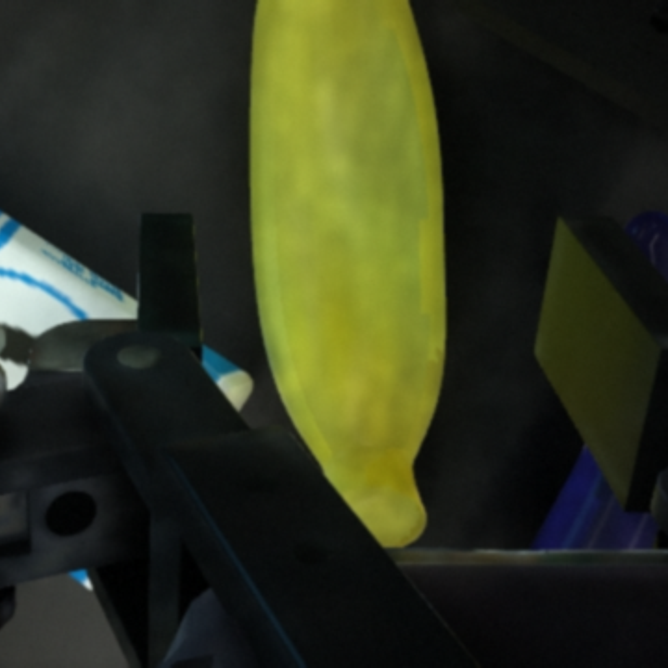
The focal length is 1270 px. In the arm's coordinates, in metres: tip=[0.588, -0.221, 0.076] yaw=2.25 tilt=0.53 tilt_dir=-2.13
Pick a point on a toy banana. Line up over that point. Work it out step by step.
Toy banana: pixel (346, 347)
Going straight down, the gripper lands at: (369, 279)
Offset right in the picture ≈ -0.004 m
Offset up in the picture ≈ -0.011 m
Picture right, in the arm's axes = (cos(yaw), sin(yaw)) = (cos(2.25), sin(2.25)) = (-0.628, 0.778)
Picture up, in the arm's axes = (-sin(yaw), cos(yaw)) = (-0.778, -0.628)
Move = offset right * picture right + offset up * picture up = -0.004 * (-0.628, 0.778) + (-0.011) * (-0.778, -0.628) = (0.011, 0.004) m
Target = tip + move = (0.588, -0.221) + (0.011, 0.004) = (0.599, -0.217) m
Distance to move = sqrt(0.011^2 + 0.004^2) = 0.012 m
Lined up before the move (within 0.02 m)? 0.012 < 0.02, so yes
